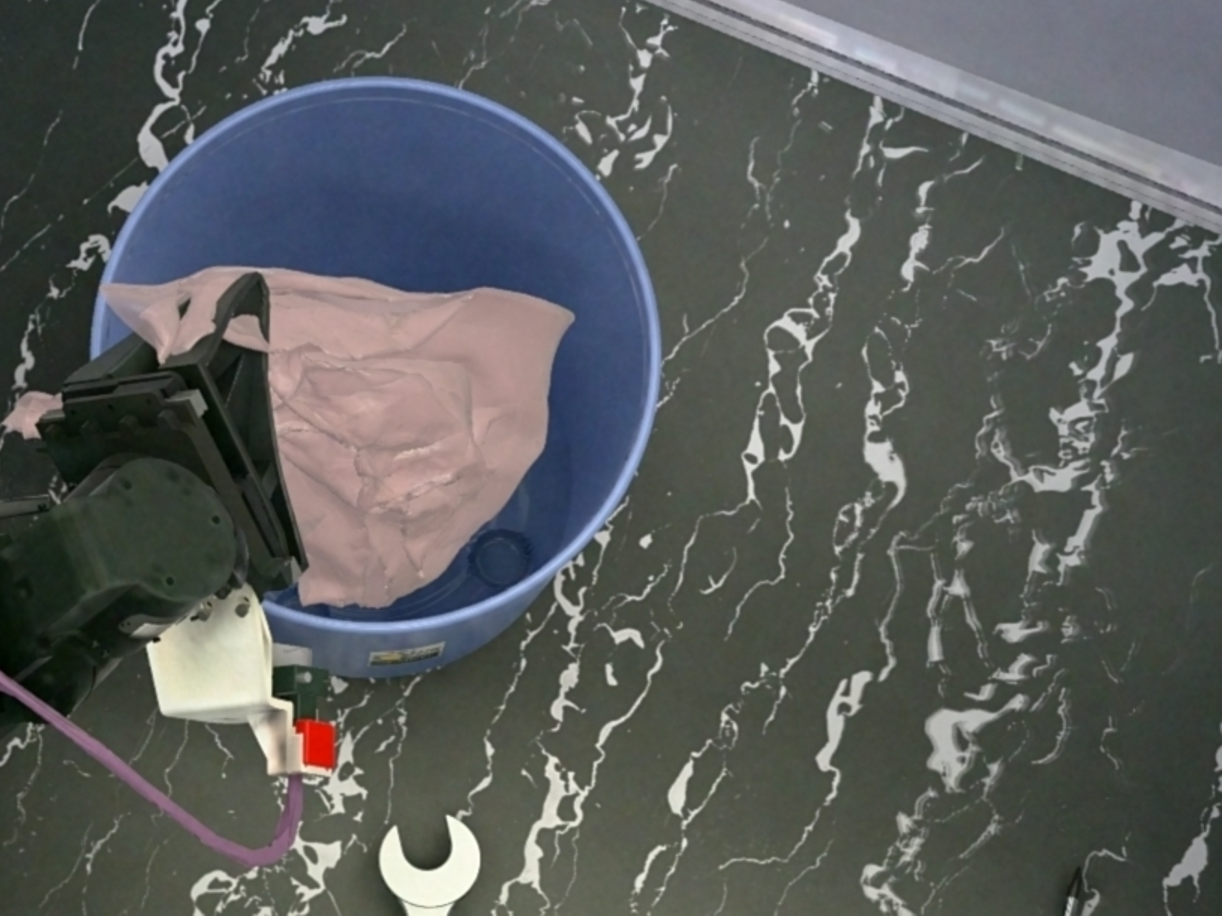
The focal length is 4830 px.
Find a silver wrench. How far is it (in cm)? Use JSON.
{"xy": [455, 877], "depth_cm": 226.5}
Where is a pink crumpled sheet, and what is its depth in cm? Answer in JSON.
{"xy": [378, 441], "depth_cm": 198.8}
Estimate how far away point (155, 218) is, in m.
2.117
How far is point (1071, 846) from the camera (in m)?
2.311
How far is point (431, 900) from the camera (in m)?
2.262
